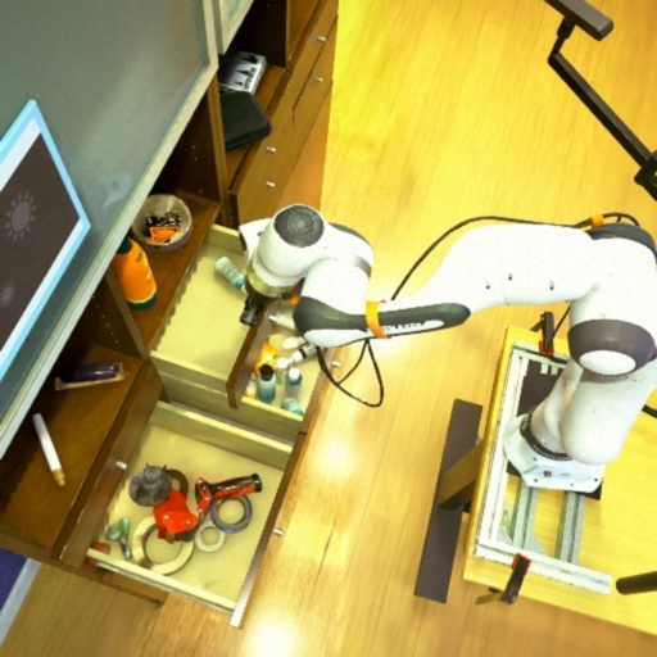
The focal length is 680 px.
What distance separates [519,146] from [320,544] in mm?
1797

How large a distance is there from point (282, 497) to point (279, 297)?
1.209 ft

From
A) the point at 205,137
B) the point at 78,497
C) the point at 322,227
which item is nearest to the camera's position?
the point at 322,227

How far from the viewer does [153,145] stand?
0.895 metres

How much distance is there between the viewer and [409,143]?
110.68 inches

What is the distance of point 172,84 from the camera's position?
891 mm

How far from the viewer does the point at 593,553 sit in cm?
147.1

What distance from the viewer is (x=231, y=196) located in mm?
1359

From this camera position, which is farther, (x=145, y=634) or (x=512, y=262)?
(x=145, y=634)

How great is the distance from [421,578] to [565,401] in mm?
1014

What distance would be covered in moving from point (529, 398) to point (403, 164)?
1465 mm

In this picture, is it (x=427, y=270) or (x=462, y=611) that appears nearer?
(x=462, y=611)

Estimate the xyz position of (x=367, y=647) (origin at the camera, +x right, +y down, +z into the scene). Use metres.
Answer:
(0.115, 0.936, 2.005)

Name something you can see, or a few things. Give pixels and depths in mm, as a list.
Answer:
- open drawer (135, 418): 1187 mm

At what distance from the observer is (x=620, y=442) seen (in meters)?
1.132

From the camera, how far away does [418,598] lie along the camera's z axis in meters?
2.072

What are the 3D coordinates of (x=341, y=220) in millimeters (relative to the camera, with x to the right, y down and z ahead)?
(52, -417, 2629)

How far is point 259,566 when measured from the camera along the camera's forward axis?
117.8 cm
